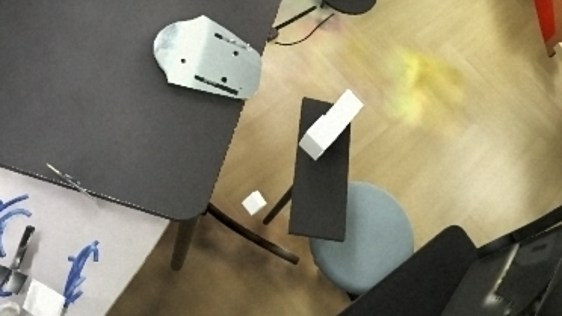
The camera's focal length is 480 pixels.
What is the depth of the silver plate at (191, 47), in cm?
97.3
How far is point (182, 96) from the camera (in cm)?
96.7
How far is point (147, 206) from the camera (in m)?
0.857
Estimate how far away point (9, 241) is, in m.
0.789
